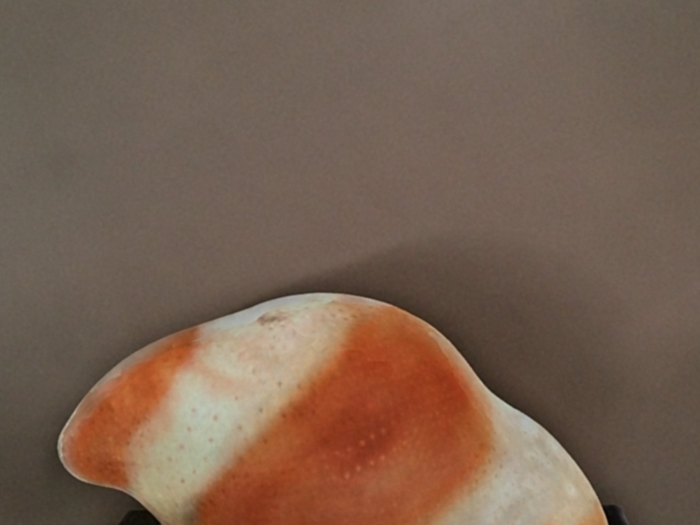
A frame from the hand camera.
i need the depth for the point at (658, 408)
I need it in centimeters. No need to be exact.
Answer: 15 cm
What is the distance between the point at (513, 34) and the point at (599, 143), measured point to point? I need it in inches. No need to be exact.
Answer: 1 in
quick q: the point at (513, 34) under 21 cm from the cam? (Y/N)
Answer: Y
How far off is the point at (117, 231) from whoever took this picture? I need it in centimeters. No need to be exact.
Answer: 16 cm
